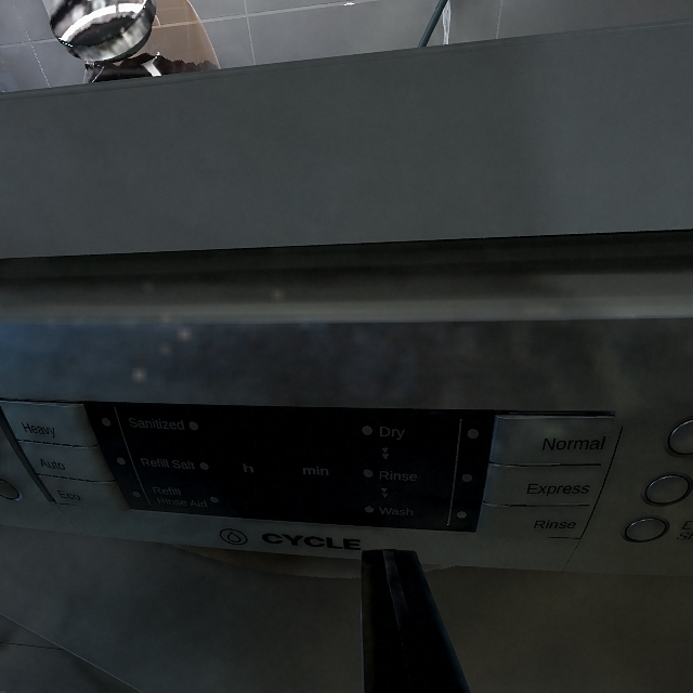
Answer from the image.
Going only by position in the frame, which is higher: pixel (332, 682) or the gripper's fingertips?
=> the gripper's fingertips
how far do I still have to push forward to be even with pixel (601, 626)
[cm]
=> 9.7 centimeters
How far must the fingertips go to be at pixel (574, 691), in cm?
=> 29.1 centimeters
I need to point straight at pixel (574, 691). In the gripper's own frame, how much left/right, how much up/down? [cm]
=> right by 15.3 centimeters; down by 18.6 centimeters
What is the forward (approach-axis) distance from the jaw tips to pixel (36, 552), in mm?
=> 100 millimeters
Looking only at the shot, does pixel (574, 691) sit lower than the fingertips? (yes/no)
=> yes
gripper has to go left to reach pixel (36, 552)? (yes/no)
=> yes
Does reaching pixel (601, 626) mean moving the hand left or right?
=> right
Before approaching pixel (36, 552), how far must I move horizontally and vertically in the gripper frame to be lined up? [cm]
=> left by 17.0 centimeters; down by 5.2 centimeters
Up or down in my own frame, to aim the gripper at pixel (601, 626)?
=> down
